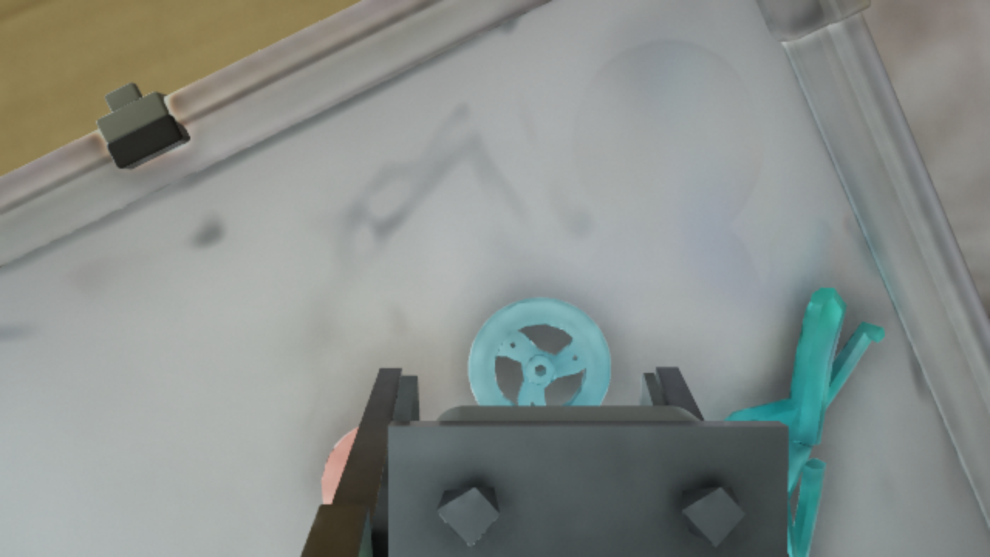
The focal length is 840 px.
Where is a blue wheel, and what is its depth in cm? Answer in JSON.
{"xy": [560, 317], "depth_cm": 17.8}
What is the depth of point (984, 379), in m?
0.180
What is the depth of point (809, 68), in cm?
17.6
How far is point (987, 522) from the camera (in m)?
0.187
